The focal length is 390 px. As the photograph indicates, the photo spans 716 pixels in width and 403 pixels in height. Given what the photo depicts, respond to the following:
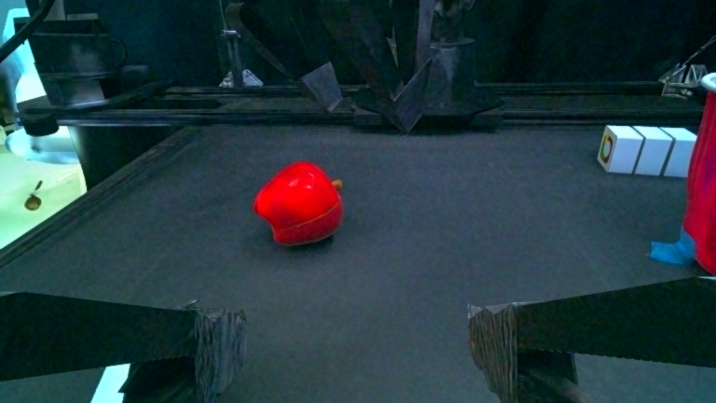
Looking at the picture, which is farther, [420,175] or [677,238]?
[420,175]

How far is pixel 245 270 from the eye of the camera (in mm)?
253

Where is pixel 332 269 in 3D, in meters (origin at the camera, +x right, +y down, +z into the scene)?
(-0.017, 0.044, 0.252)

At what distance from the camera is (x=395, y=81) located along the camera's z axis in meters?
0.171

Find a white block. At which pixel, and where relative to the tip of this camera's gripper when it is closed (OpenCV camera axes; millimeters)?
[621, 160], offset (247, -75, 249)

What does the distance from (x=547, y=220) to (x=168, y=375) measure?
284 mm

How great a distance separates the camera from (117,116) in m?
0.565

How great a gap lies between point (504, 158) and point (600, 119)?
0.197 metres

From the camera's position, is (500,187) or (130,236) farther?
(500,187)

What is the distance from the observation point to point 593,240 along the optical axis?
27.3cm

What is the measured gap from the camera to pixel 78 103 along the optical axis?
589 millimetres

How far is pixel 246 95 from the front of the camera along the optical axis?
27.70 inches

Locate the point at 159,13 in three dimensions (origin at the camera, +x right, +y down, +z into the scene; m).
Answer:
(-0.356, -0.338, 0.696)

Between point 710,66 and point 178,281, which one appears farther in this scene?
point 710,66

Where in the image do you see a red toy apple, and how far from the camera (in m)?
[306,193], 0.246 m

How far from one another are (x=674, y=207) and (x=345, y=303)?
28.0cm

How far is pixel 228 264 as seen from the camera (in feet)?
0.854

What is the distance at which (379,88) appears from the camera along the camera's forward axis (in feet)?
0.569

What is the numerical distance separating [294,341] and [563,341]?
0.511ft
